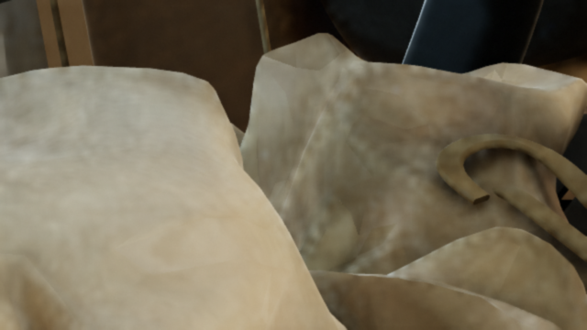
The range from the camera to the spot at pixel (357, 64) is 68.7 cm.
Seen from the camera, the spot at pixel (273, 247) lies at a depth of 48.1 cm.
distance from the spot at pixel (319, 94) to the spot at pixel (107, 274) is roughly 24.3 cm
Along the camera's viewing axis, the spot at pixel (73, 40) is 129.4 cm out.
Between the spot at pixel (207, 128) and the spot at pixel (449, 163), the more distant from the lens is the spot at pixel (449, 163).
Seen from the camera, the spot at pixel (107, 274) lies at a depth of 45.9 cm.
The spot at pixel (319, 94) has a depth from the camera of 69.2 cm.
